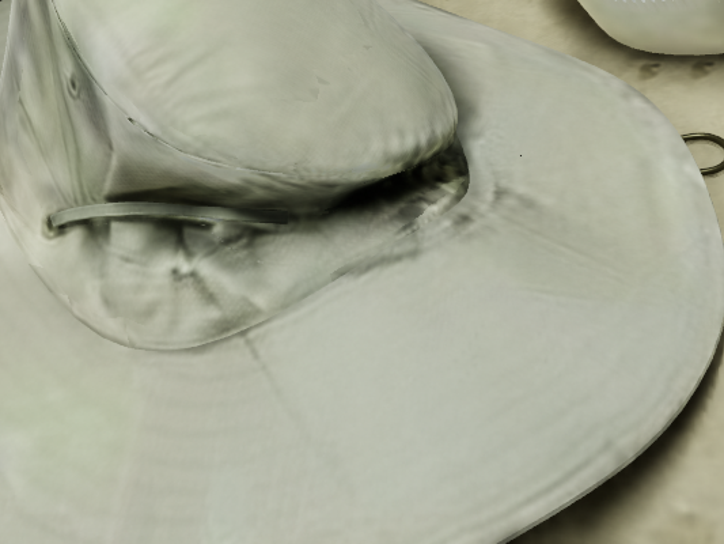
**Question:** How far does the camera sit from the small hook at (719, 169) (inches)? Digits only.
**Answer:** 11.5

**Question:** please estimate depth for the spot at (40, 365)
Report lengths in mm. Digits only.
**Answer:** 258

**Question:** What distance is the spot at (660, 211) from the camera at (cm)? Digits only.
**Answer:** 27.0

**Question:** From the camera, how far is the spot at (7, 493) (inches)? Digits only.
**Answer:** 9.0

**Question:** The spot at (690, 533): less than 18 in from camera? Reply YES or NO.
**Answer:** YES.

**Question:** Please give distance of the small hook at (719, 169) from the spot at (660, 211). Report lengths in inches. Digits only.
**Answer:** 1.7

